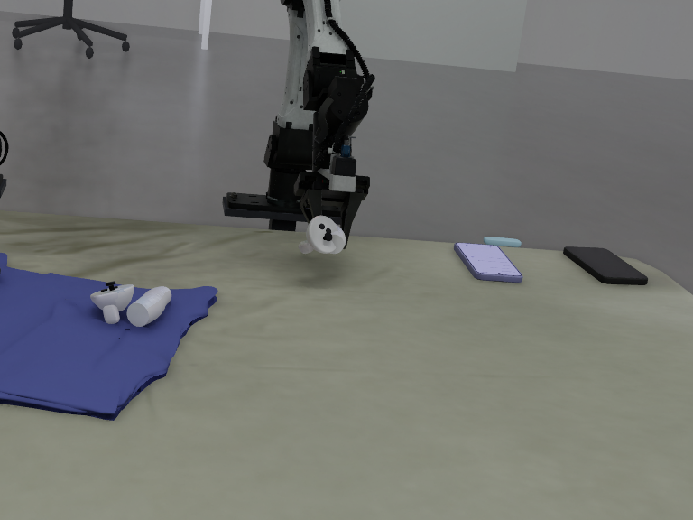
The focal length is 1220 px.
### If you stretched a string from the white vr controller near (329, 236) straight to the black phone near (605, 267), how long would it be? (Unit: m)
The actual distance between the white vr controller near (329, 236) and the black phone near (605, 267) is close to 0.53 m.

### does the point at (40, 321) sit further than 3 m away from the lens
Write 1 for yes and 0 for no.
0

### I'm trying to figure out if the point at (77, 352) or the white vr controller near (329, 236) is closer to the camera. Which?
The point at (77, 352) and the white vr controller near (329, 236) differ in depth, and the closer of them is the point at (77, 352).

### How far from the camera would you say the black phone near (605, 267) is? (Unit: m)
The estimated depth of the black phone near (605, 267) from the camera is 1.97 m.

